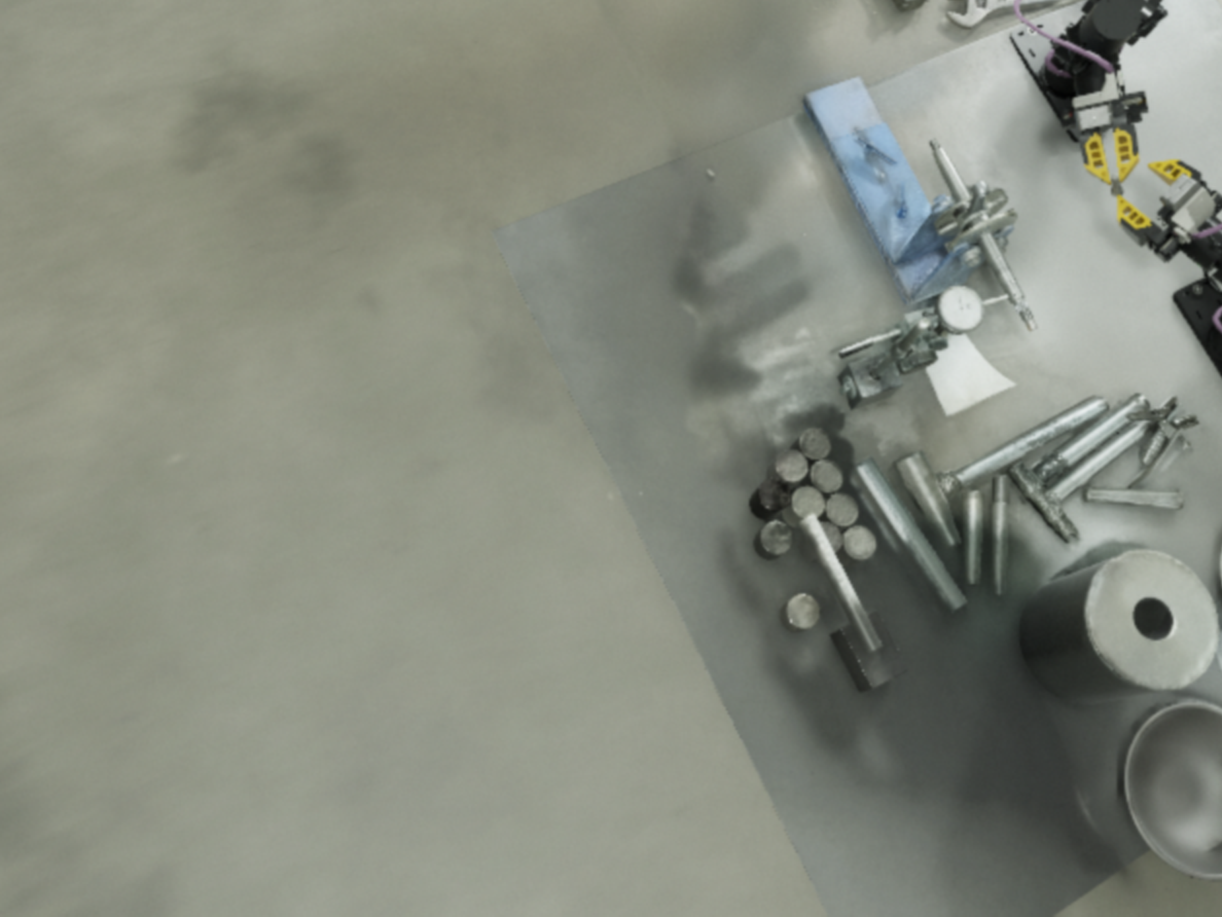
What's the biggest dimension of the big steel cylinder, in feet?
About 0.8ft
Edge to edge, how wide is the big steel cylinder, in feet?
About 0.5ft
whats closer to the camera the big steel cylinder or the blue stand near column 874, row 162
The big steel cylinder
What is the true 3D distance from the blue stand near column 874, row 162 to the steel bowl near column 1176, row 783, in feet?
About 3.0ft
